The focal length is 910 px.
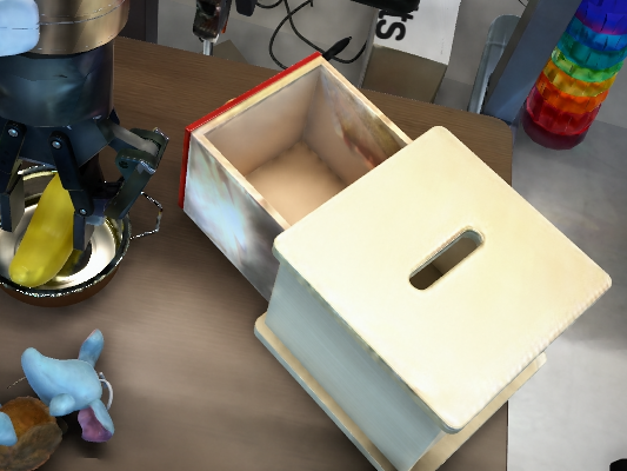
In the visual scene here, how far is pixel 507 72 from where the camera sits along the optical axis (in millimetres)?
1508

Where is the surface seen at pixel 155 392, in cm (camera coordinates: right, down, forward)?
(-10.0, 10.0, 58.0)

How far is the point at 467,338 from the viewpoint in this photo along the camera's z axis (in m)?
0.508

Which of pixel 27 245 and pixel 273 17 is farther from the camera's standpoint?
pixel 273 17

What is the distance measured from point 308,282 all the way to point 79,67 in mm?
167

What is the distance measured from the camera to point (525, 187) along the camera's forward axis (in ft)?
5.252

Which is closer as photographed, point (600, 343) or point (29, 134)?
point (29, 134)

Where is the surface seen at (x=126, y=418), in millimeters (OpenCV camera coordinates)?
(-116, 114, 568)

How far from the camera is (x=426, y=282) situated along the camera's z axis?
64.4 centimetres

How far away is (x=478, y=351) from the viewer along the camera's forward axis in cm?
50.5

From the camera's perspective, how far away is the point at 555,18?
1389mm

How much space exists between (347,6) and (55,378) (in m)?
1.348

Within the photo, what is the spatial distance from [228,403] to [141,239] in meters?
0.133

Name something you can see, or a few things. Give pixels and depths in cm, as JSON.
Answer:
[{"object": "wooden box", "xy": [453, 325], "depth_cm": 51.1}]

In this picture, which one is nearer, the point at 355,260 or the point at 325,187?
the point at 355,260

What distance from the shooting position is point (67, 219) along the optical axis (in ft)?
1.970

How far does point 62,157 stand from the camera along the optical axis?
52.9 centimetres

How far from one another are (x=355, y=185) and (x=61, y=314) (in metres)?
0.211
